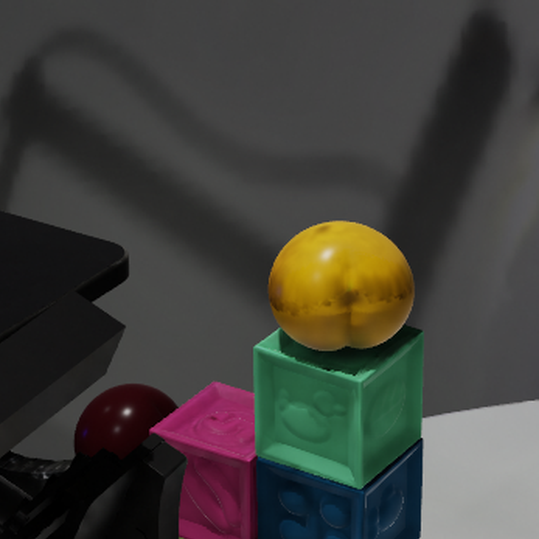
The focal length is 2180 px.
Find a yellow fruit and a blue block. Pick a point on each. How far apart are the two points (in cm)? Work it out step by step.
Yellow fruit: at (361, 295), depth ≈ 90.6 cm
Blue block: at (302, 536), depth ≈ 97.4 cm
Gap across the image ≈ 10.5 cm
Depth gap = 97.4 − 90.6 = 6.8 cm
Total distance = √(gap across the image² + depth gap²) = √(10.5² + 6.8²) = 12.5 cm
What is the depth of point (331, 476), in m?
0.946
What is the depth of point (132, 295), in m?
2.280
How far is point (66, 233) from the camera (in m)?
1.367
